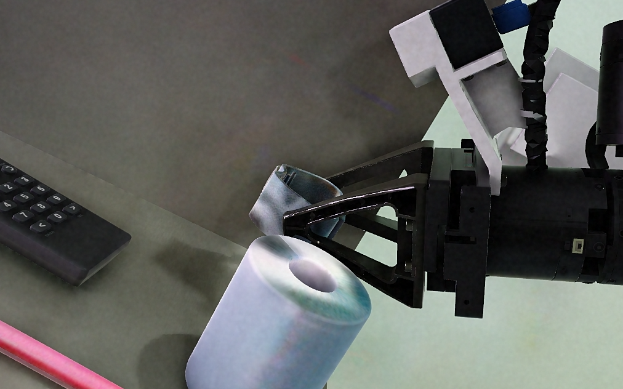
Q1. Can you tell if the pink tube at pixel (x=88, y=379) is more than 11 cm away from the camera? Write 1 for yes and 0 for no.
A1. 1

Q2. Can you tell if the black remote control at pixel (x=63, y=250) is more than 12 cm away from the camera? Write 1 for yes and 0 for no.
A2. 1

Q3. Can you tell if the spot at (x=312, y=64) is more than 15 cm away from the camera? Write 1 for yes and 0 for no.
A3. 1

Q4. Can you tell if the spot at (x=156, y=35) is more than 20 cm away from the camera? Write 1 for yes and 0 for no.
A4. 1

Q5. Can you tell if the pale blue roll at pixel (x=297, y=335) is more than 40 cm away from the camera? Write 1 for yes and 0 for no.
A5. 0

